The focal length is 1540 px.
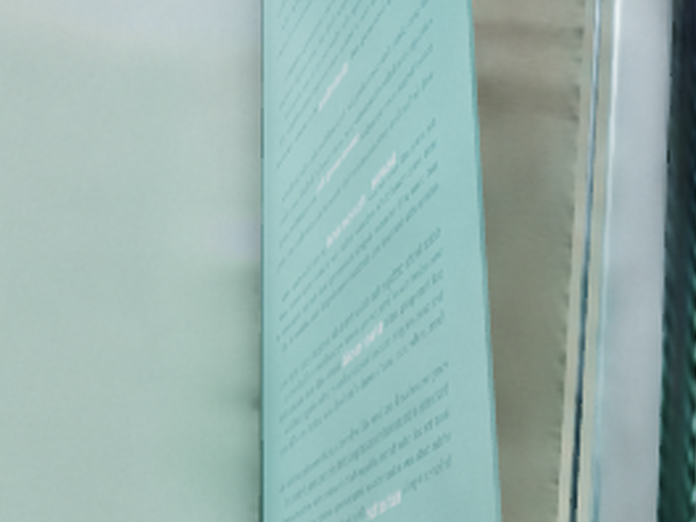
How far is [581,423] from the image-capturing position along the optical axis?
0.358 m

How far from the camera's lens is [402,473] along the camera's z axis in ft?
1.047

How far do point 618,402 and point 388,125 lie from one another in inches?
3.13

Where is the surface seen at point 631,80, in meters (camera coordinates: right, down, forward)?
(0.067, -0.042, 0.366)

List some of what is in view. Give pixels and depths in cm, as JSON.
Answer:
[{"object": "green book", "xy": [22, 280], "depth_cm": 43.2}]

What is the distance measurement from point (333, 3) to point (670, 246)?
108 mm

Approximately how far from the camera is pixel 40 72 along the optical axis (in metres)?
0.455

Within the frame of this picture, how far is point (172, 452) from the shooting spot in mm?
424

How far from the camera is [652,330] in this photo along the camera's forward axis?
1.124ft

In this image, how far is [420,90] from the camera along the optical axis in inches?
12.95

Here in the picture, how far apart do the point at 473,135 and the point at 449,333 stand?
0.126ft

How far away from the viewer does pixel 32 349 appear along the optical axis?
0.426m

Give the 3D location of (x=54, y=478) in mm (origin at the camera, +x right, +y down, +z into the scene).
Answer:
(-80, 59, 414)

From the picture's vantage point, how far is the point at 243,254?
1.474 ft

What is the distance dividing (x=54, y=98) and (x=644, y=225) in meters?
0.188
